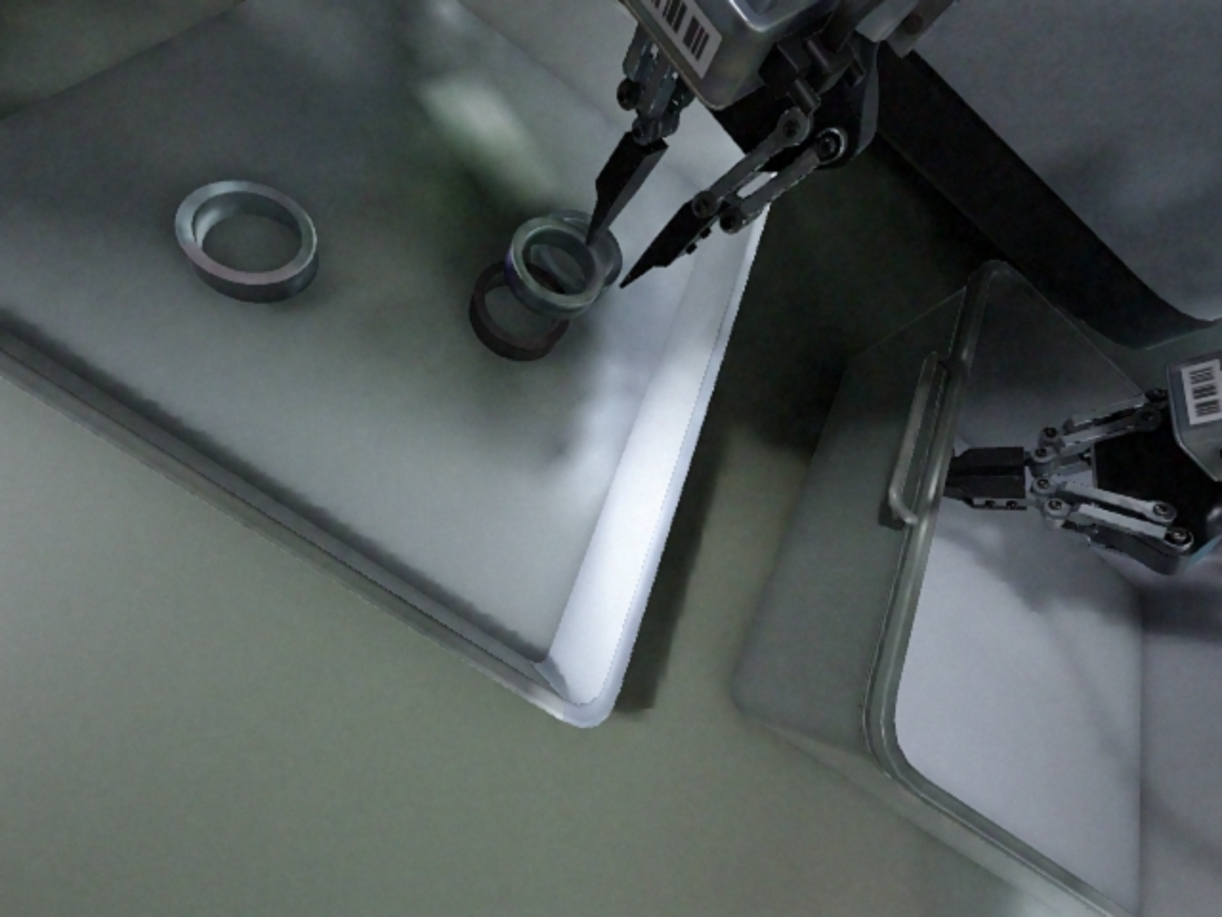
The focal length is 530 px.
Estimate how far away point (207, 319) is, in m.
0.234
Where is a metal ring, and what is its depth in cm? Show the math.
Location: (516, 277)
Edges: (510, 247), (599, 291)
Size in pixels = √((599 − 510)² + (291 − 247)²) = 99 px
Actual size ≈ 5.1 cm
Depth = focal length × actual size / size in pixels = 530 × 5.1 / 99 = 27.3 cm
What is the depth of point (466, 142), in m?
0.315
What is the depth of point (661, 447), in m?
0.268
